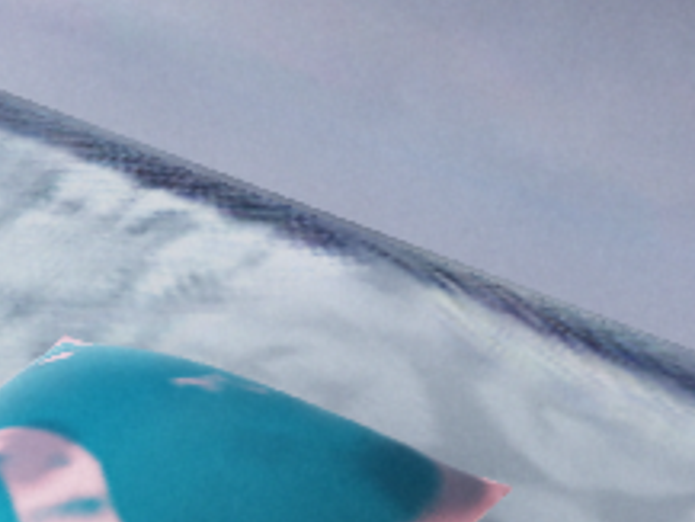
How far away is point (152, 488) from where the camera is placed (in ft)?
0.80

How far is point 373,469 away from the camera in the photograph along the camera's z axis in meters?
0.25

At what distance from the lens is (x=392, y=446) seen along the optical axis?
258 millimetres

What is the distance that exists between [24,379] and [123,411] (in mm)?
17

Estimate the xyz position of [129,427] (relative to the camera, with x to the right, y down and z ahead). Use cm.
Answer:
(-2.0, 1.5, 25.1)

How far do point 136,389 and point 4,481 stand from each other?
17 mm

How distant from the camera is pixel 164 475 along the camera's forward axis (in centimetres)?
24.6

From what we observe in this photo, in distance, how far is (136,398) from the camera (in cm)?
25.5

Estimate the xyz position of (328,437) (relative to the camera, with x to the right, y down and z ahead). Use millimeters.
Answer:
(-2, 16, 254)

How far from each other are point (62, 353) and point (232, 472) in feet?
0.10

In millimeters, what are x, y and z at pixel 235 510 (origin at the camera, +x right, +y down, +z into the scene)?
(-10, 22, 244)

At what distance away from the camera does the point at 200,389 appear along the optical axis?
0.26 m

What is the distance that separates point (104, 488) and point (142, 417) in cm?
1.1

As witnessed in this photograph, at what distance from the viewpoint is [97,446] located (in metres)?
0.25

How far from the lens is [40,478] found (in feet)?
0.81

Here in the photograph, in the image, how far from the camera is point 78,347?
274mm
